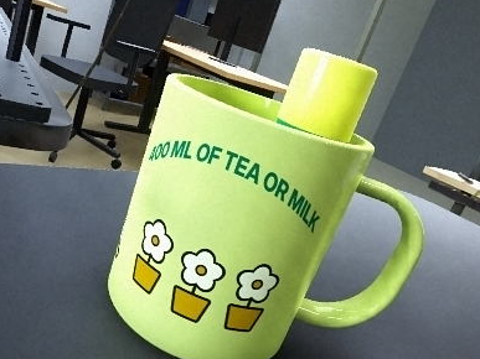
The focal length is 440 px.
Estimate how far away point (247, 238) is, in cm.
14.9
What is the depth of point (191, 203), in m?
0.152
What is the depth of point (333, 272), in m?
0.286
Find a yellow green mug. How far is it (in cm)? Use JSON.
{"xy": [191, 271], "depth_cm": 15.6}
